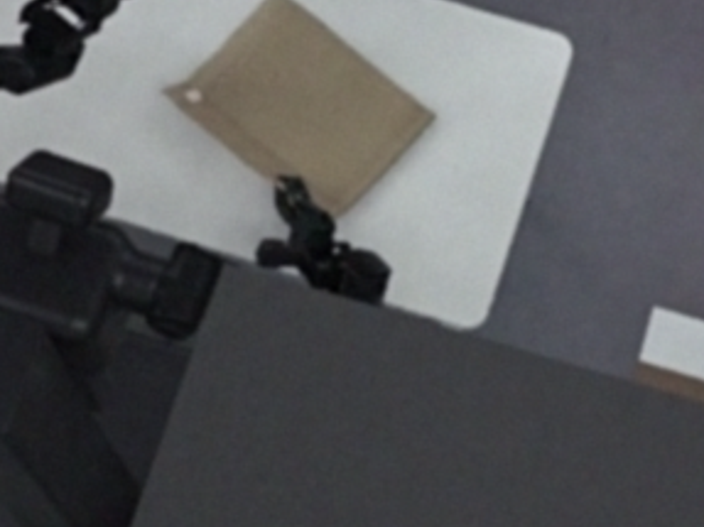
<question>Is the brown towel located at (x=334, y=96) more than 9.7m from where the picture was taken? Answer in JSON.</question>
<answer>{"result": false}</answer>
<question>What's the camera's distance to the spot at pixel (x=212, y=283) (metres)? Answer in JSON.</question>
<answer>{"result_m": 3.84}</answer>
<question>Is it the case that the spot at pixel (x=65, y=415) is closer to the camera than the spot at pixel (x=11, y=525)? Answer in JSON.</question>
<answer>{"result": true}</answer>
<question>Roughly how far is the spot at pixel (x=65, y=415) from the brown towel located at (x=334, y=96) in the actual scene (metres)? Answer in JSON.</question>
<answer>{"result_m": 0.88}</answer>
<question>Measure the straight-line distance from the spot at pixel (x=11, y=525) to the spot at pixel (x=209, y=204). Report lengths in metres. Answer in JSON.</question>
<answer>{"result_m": 0.81}</answer>
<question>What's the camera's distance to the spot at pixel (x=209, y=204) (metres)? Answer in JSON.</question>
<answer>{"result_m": 4.45}</answer>
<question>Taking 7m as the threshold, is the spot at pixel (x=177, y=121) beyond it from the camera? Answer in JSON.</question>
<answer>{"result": false}</answer>
